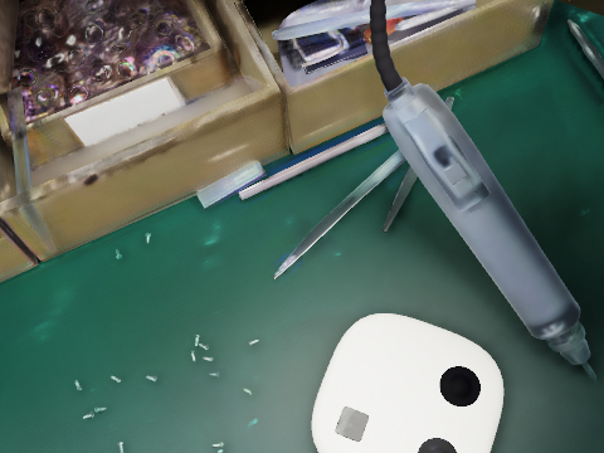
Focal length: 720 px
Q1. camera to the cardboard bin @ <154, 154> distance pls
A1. 480 mm

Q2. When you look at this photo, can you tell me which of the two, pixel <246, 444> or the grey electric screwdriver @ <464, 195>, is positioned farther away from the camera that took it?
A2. Pixel <246, 444>

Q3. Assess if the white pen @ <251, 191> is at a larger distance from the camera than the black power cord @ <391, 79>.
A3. Yes

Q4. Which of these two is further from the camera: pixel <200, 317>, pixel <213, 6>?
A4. Pixel <213, 6>

